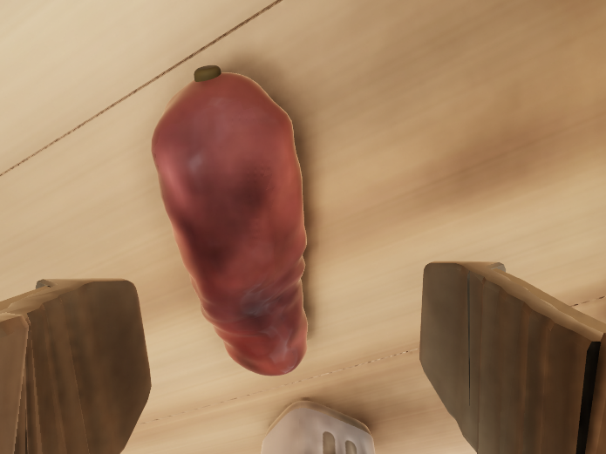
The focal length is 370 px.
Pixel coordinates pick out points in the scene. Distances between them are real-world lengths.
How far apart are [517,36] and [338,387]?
17.7cm

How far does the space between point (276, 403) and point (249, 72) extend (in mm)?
179

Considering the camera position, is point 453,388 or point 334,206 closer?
point 453,388

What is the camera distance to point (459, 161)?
0.130 meters

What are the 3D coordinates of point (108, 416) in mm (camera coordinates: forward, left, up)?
(67, 36, -35)

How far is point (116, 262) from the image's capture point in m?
0.161

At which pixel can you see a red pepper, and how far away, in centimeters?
(235, 159), 9.9 centimeters

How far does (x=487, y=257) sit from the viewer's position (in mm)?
152

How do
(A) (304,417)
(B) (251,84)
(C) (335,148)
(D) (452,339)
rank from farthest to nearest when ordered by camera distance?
1. (A) (304,417)
2. (C) (335,148)
3. (B) (251,84)
4. (D) (452,339)

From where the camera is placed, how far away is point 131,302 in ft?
0.246

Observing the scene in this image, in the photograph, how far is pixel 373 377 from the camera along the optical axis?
19.7 cm

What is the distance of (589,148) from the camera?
0.413 feet

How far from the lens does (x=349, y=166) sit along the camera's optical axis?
13.2 centimetres

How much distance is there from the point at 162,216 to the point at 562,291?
6.72 inches

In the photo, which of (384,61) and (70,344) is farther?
(384,61)

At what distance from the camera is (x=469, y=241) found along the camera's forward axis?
148mm

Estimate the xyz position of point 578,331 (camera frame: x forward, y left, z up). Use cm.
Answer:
(4.7, -3.5, -1.3)

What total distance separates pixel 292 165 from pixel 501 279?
65 millimetres
